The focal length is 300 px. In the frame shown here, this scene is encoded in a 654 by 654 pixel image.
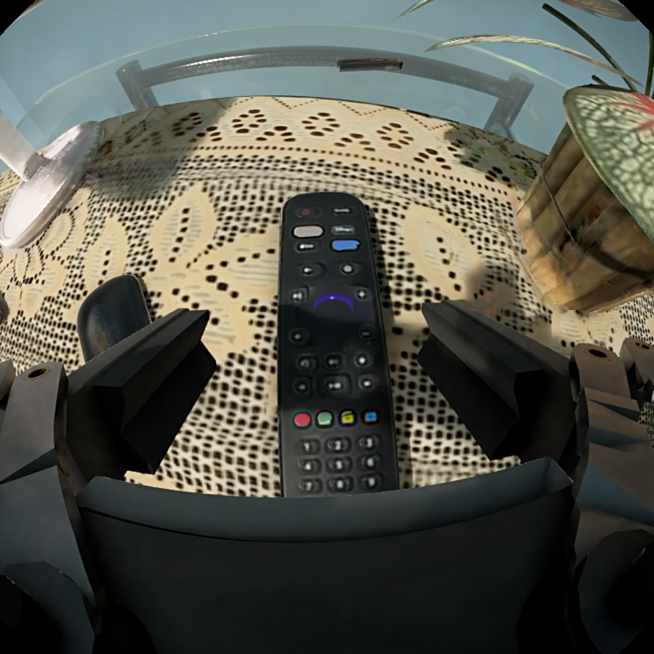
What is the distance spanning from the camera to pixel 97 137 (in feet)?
0.615

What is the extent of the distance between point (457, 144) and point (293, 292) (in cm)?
19.3

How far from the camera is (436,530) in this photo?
0.065 ft

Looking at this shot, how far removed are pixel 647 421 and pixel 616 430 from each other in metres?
0.272

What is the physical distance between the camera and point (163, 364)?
0.204 feet

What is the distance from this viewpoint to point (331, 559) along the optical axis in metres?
0.018

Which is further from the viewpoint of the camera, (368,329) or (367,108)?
(367,108)

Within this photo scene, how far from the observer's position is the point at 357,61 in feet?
0.748

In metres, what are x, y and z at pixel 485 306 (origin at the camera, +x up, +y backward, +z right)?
(0.012, -0.159, 0.093)

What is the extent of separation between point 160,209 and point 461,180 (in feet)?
0.705

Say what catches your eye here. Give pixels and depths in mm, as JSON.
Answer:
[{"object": "potted plant", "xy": [596, 201], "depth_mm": 97}, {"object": "thin dark bar", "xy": [387, 65], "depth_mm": 231}, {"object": "white table mirror", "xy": [20, 213], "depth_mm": 167}, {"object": "black tv remote", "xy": [336, 357], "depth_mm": 131}]

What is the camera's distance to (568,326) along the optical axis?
6.25 inches

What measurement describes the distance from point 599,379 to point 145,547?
2.30 inches

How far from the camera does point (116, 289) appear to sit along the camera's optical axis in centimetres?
14.5

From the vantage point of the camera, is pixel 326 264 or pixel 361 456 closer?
pixel 361 456

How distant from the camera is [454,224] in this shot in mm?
176

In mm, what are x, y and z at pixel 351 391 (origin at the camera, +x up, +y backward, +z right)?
(-28, -127, 10)

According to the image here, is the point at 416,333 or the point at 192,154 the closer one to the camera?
the point at 416,333
